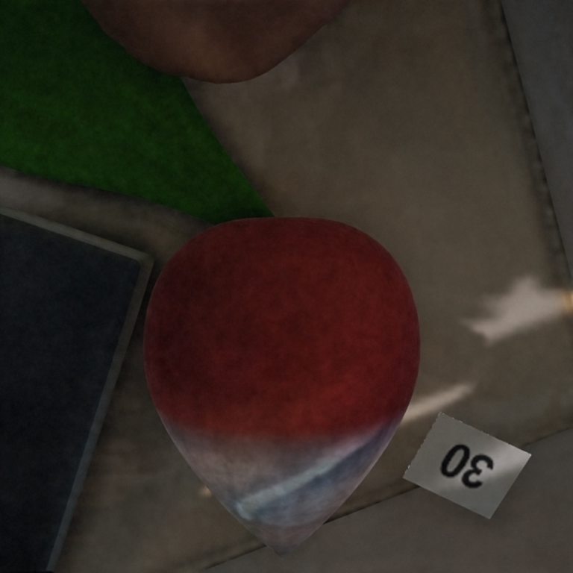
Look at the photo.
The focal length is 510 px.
the depth at the plush radish @ x=275, y=329? I need it in cm. No need to be exact. 10
Which one's further back, pixel x=265, y=395 or pixel x=22, y=248? pixel x=22, y=248
Please report the distance between the lens and pixel x=80, y=479. I need it in cm. No need to be exact. 16
what depth is pixel x=168, y=136 at
I need it in cm. No need to be exact. 15
Is the camera more than 8 centimeters away from pixel x=23, y=384? yes
How far away from the viewer does pixel x=543, y=60 sit? I need it in cm. No need to be exact. 16
